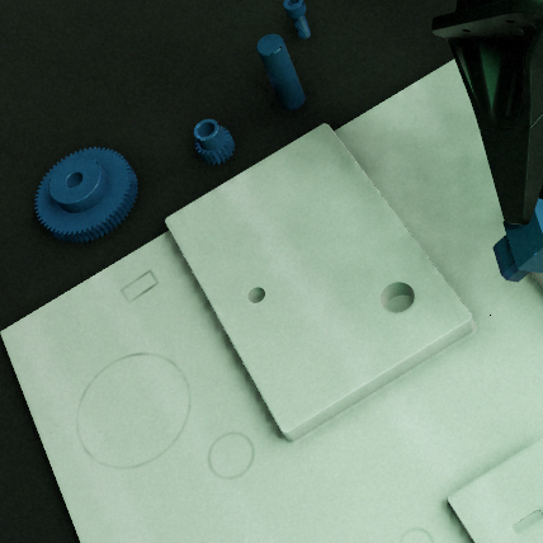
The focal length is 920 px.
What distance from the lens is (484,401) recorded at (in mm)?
424

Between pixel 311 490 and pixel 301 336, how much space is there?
0.075 metres

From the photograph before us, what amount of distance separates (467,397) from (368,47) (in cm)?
23.9

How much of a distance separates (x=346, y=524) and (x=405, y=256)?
0.439 feet

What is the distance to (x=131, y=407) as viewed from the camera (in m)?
0.477

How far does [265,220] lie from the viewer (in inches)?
19.44

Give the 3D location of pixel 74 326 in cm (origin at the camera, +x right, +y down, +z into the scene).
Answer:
(-10.8, 3.0, 51.2)

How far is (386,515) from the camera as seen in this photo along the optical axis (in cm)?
41.1

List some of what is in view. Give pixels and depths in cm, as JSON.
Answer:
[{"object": "blue small gear", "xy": [216, 147], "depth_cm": 54.1}, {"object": "blue rectangular block", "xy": [516, 251], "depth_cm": 33.1}, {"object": "blue screw", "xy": [289, 5], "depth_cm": 56.2}, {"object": "blue cylinder", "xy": [272, 58], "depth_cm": 51.4}]

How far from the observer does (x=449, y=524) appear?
0.401 meters

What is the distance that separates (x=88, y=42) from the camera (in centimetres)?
63.4

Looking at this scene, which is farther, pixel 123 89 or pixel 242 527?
pixel 123 89

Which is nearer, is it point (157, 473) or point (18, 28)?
point (157, 473)

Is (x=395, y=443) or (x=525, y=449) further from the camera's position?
(x=395, y=443)

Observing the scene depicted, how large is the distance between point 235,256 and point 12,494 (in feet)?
0.551

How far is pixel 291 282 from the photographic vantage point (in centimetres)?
47.0

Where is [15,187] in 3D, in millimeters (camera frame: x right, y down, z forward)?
(-160, -53, 587)

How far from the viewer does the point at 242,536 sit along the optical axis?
0.426m
